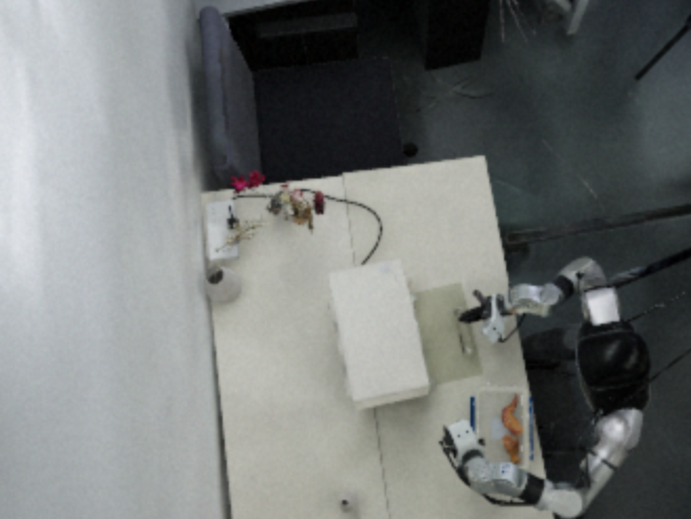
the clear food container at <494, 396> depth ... 2.14 m
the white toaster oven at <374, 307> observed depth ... 2.03 m
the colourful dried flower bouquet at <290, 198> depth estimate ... 2.12 m
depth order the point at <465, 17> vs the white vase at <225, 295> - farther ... The point at <465, 17>
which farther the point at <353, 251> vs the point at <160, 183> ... The point at <353, 251>
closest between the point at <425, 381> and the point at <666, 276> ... The point at <425, 381>
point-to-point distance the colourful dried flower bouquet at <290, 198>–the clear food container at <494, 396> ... 0.70 m
